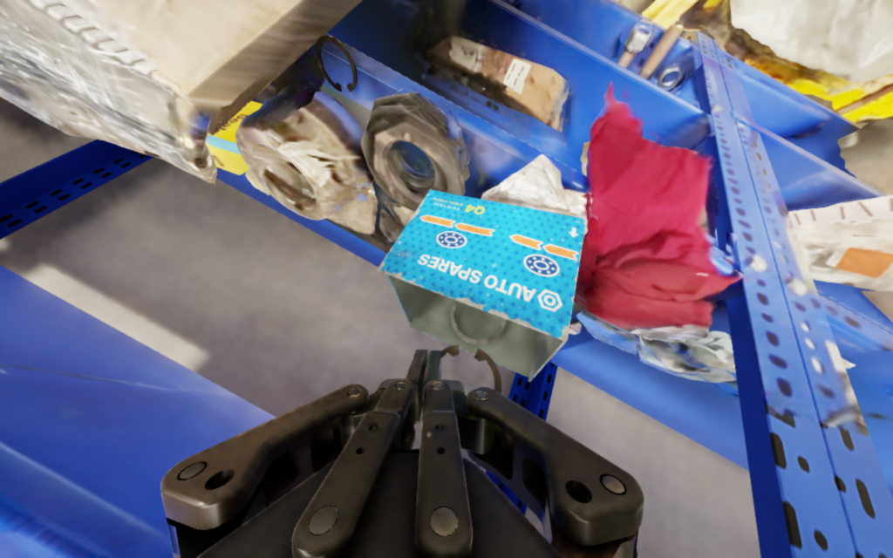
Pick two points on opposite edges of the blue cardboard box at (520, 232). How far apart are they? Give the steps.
Real span ≈ 21.5 cm
Opposite edges: (447, 342), (560, 172)
Span in pixels = √((560 - 447)² + (342 - 172)²) = 204 px
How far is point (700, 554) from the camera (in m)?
0.544
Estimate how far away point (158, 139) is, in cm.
20.3
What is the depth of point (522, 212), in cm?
23.2
